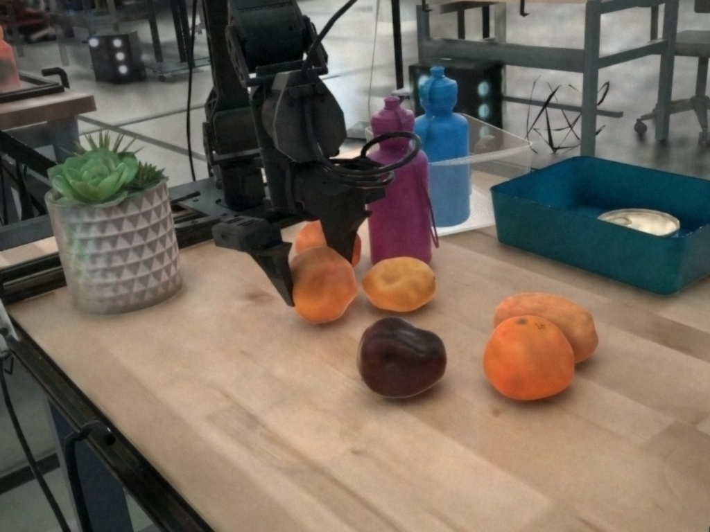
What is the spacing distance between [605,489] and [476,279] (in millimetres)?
358

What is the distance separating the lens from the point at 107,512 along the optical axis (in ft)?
3.90

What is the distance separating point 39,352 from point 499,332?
45.1 centimetres

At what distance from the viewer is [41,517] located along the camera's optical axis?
1.83 m

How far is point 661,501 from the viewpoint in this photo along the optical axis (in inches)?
20.82

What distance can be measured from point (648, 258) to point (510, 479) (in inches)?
13.11

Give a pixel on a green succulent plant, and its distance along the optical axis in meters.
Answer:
(100, 253), 0.834 meters

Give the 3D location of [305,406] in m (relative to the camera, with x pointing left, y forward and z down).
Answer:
(0.042, 0.669, 0.119)

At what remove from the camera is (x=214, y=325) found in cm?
82.1

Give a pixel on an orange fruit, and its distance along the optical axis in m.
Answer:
[331,294], 0.762 m

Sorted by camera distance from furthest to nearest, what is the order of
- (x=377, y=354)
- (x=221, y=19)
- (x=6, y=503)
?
(x=6, y=503) → (x=221, y=19) → (x=377, y=354)

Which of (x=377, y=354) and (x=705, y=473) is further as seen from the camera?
(x=377, y=354)

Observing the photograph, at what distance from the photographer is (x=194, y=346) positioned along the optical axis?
0.78 m

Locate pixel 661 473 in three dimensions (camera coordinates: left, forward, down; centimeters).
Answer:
(-21.6, 55.5, 14.6)

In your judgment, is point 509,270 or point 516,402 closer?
point 516,402

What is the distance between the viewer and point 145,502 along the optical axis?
0.56 meters

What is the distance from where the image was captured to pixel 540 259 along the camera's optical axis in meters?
0.91

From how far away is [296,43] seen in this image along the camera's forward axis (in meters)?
0.71

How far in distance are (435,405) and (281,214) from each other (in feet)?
0.78

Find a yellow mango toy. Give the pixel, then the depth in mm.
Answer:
(417,279), 788 mm
